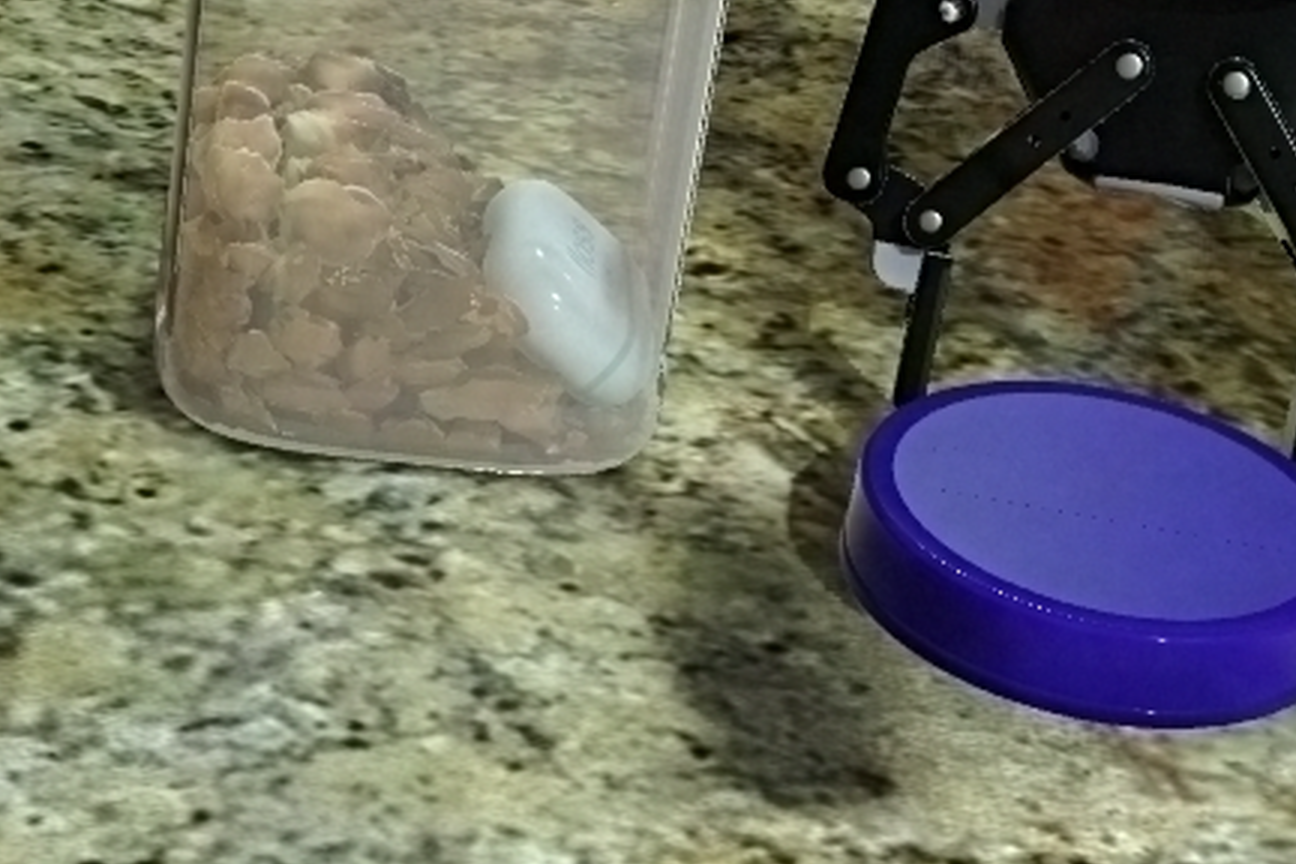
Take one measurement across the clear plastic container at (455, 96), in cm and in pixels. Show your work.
True size: about 11.1 cm
Edge pixels: (180, 70), (707, 121)
Size in pixels = sqrt((707 - 180)^2 + (121 - 70)^2) = 529 px
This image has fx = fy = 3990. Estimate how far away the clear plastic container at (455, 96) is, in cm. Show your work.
Distance from the camera = focal length * true size / size in pixels = 3990 * 11.1 / 529 = 83.7 cm
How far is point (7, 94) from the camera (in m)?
1.006
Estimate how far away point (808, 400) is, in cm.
94.5
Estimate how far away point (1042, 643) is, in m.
0.838
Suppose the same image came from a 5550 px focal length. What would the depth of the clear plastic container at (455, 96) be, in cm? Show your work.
Distance from the camera = focal length * true size / size in pixels = 5550 * 11.1 / 529 = 116.5 cm
